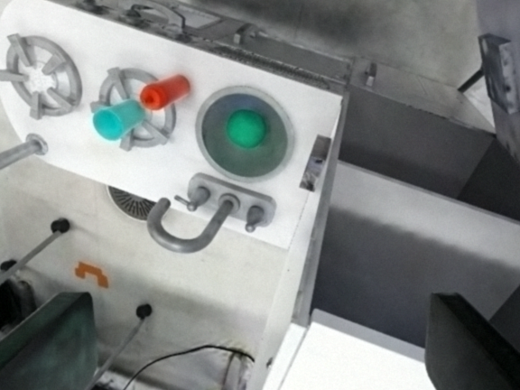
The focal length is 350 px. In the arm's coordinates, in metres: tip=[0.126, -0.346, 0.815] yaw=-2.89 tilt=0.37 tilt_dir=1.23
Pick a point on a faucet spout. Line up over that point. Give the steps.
Faucet spout: pixel (153, 225)
Where the gripper would land: (353, 24)
Offset right in the image ≈ -0.234 m
Offset up in the image ≈ -0.212 m
Image right, in the arm's axes = (cos(yaw), sin(yaw)) = (cos(-2.89), sin(-2.89)) = (-0.969, -0.249)
Image up, in the arm's axes = (-sin(yaw), cos(yaw)) = (0.249, -0.969)
Move = offset right · image right + offset up · image up = -0.234 · (-0.969, -0.249) + (-0.212) · (0.249, -0.969) = (0.174, 0.264) m
New position = tip + move = (0.126, -0.346) + (0.174, 0.264) = (0.300, -0.082) m
Distance to move = √(0.174² + 0.264²) = 0.316 m
Lined up to begin with (within 0.02 m)? 0.316 ≥ 0.02, so no
